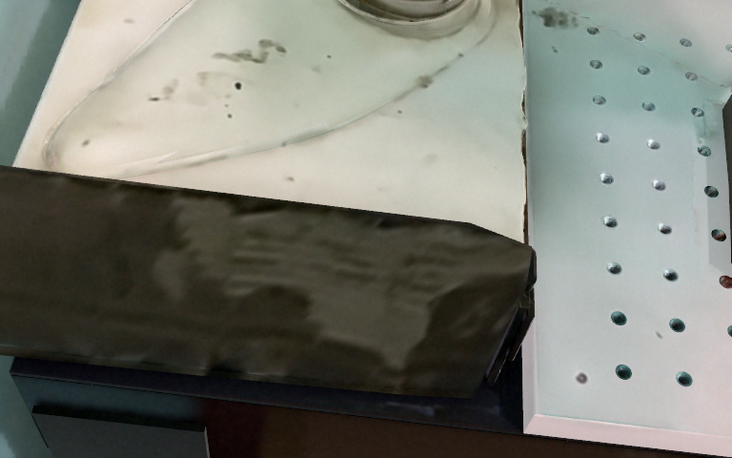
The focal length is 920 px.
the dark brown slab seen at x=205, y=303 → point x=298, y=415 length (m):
0.068
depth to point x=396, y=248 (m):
0.325
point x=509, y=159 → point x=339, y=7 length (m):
0.098
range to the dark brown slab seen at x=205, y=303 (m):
0.349
